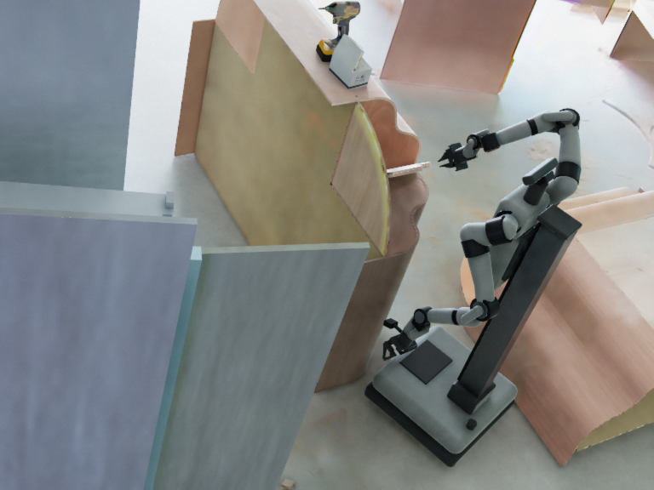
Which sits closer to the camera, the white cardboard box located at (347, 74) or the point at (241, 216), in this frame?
white cardboard box located at (347, 74)

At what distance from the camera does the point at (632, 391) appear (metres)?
3.89

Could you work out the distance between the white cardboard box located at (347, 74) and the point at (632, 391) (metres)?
1.75

